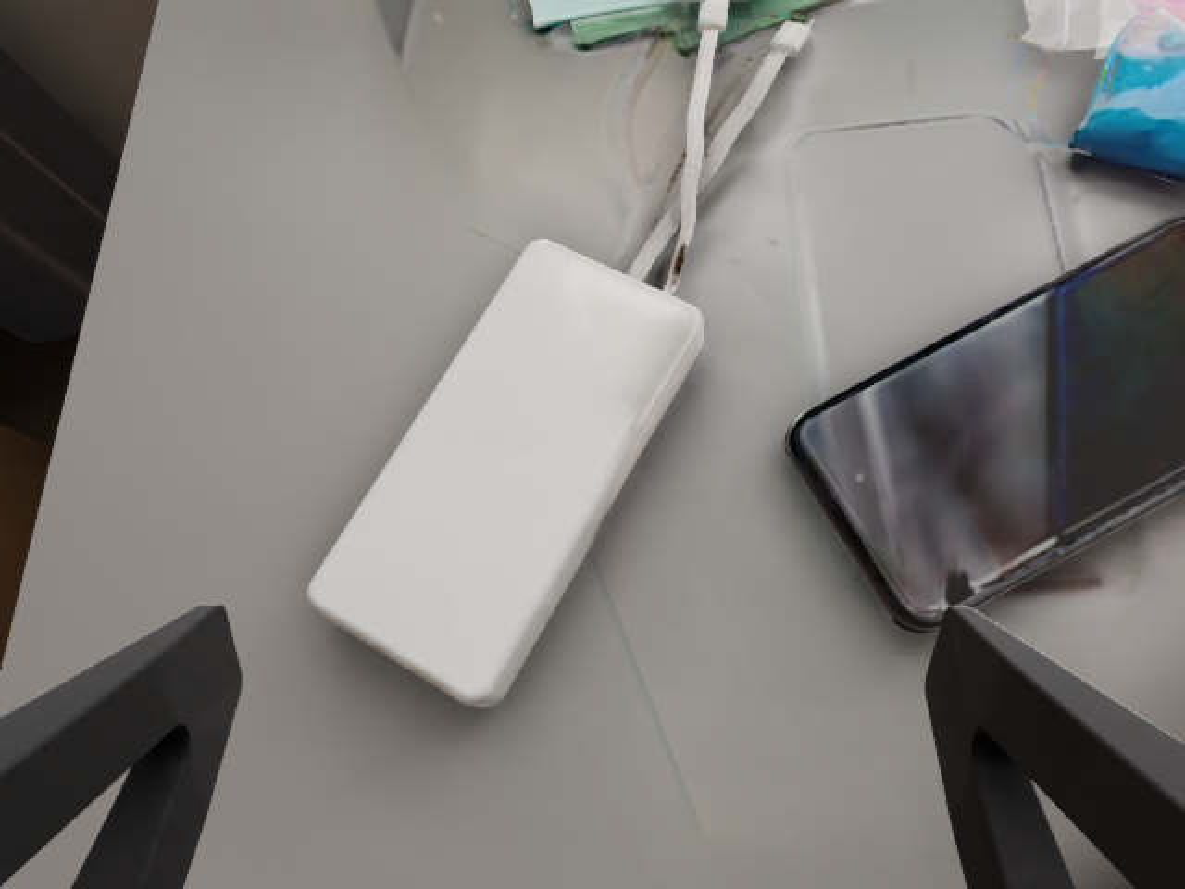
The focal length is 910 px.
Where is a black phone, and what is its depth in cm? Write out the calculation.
Location: (952, 504)
Edge pixels: (976, 318), (1095, 542)
Apparent size = √((1095 − 976)² + (542 − 318)²) = 254 px
Real size ≈ 7.9 cm
Distance = focal length × real size ÷ apparent size = 910 × 7.9 ÷ 254 = 28.3 cm
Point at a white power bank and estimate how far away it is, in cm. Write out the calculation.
Location: (565, 410)
Edge pixels: (394, 661), (619, 272)
Apparent size = √((619 − 394)² + (661 − 272)²) = 449 px
Real size ≈ 14.3 cm
Distance = focal length × real size ÷ apparent size = 910 × 14.3 ÷ 449 = 29.0 cm
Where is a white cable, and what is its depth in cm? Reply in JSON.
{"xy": [724, 139], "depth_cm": 33.3}
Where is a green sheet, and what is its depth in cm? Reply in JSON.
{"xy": [597, 25], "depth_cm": 36.6}
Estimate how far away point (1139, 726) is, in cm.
8.0
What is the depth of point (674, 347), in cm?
29.2
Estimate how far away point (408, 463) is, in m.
0.290
